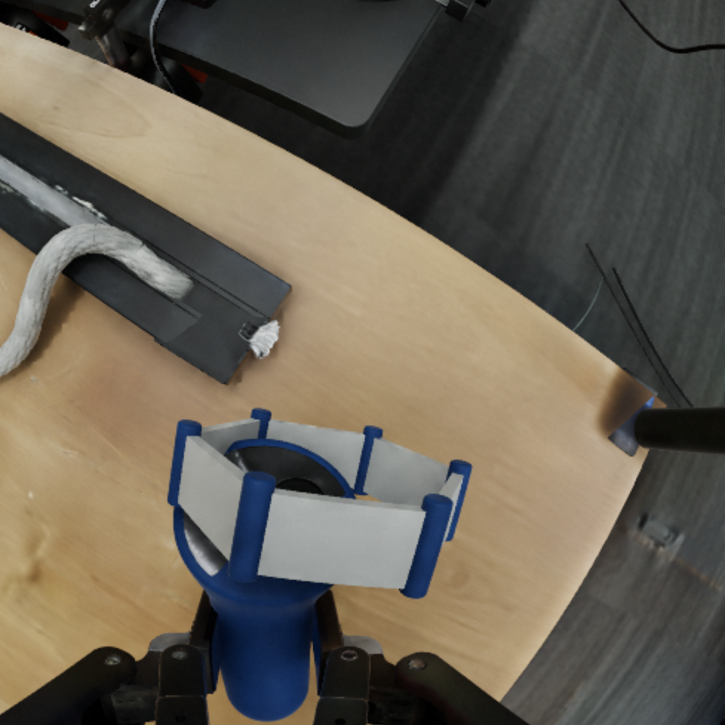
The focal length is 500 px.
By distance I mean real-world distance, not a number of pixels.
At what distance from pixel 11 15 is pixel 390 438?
1.812 ft

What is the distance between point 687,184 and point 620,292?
48.8 centimetres

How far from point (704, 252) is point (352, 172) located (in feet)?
3.504

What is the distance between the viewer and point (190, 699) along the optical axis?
9.4cm

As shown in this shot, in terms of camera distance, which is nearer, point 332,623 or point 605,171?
point 332,623

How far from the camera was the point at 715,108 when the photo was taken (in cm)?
130.6

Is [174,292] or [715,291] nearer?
[174,292]

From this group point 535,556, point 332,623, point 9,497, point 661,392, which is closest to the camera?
point 332,623

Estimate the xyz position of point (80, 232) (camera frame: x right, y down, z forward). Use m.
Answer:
(-0.155, -0.072, 0.239)

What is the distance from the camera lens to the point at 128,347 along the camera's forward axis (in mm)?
279

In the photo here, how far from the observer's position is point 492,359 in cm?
31.5

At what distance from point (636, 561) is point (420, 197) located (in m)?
1.082

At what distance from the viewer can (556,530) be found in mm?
316

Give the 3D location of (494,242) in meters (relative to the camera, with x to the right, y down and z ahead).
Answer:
(0.311, -0.272, 1.114)

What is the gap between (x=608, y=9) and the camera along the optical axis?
1.262 m

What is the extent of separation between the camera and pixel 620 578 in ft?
3.685

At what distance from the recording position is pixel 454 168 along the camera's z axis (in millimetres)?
1112
